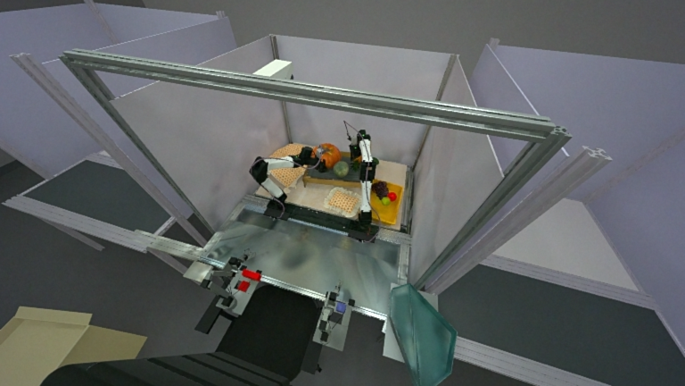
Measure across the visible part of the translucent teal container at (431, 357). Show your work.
Real size ≈ 27.2 cm
Opposite edges: (397, 343), (449, 323)
Size in the image = √((449 - 397)² + (343 - 323)²) = 56 px
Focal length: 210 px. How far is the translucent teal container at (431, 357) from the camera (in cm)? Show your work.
Distance = focal length × real size / size in the image = 210 × 27.2 / 56 = 102.0 cm
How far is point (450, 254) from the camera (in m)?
0.797
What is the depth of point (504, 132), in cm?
42.7
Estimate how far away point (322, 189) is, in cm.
162.4
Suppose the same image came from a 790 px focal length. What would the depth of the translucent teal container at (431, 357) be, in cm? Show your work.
Distance = focal length × real size / size in the image = 790 × 27.2 / 56 = 383.7 cm
